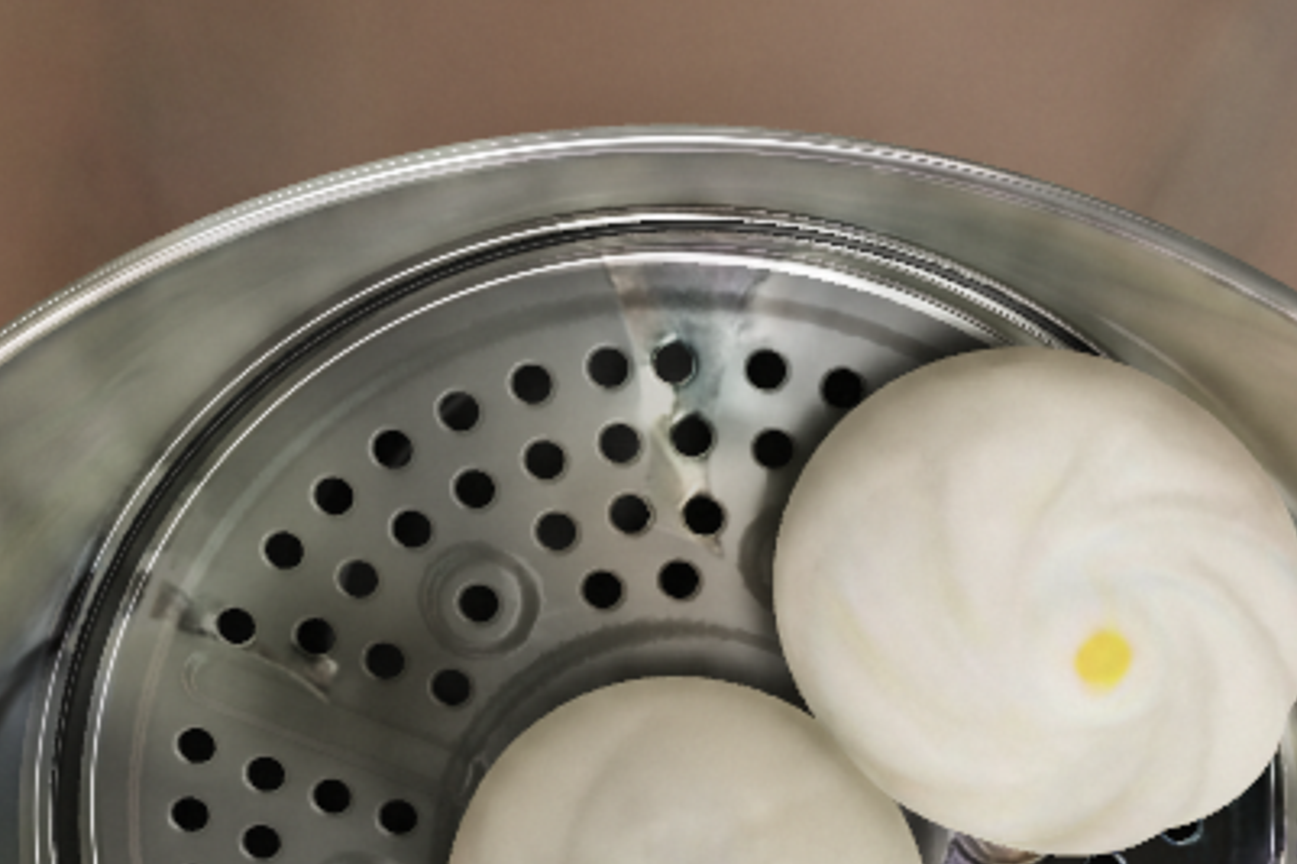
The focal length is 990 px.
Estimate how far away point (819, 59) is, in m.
0.289
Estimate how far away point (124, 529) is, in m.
0.172
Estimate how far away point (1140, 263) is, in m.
0.099
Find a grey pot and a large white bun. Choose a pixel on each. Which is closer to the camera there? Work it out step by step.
Grey pot: at (130, 545), depth ≈ 17.3 cm
Large white bun: at (1023, 674), depth ≈ 13.2 cm
Compare the depths: 13.2 < 17.3
Closer to the camera: large white bun
